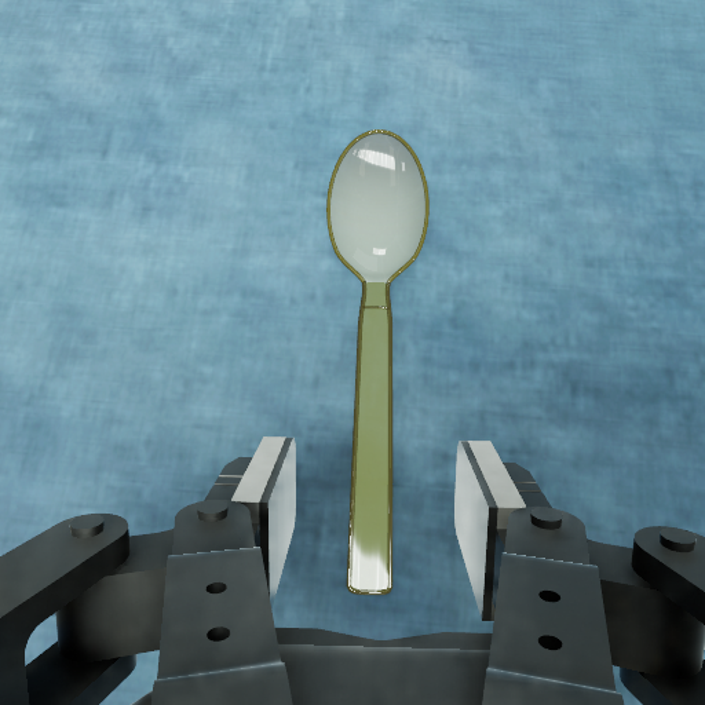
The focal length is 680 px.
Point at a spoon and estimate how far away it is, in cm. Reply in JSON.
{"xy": [388, 233], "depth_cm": 21.3}
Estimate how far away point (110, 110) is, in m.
0.230
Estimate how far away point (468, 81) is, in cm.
23.2
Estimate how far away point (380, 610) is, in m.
0.177
